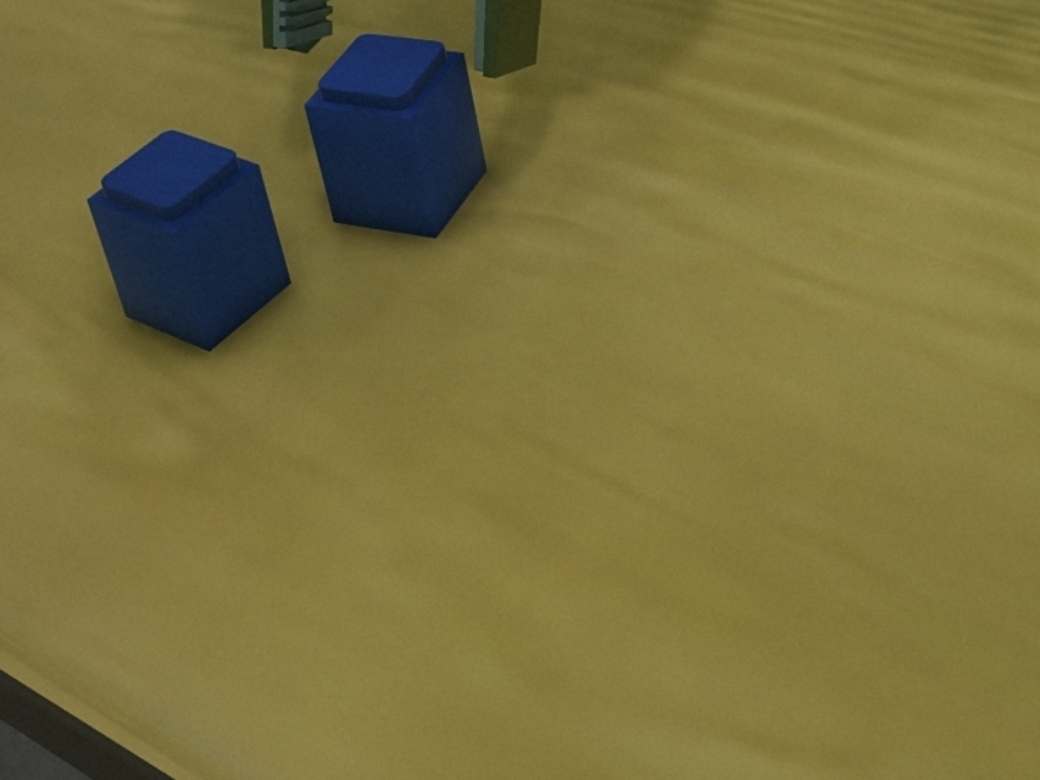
Query: How far should the jaws open to grab the dark blue brick @ [402, 157]?
[A] 45 mm [B] 79 mm [C] 137 mm [D] 26 mm
Result: [A]
Query: How far does the dark blue brick @ [402, 157] lie from the point of view of this shot?
[A] 1217 mm [B] 567 mm
Result: [B]
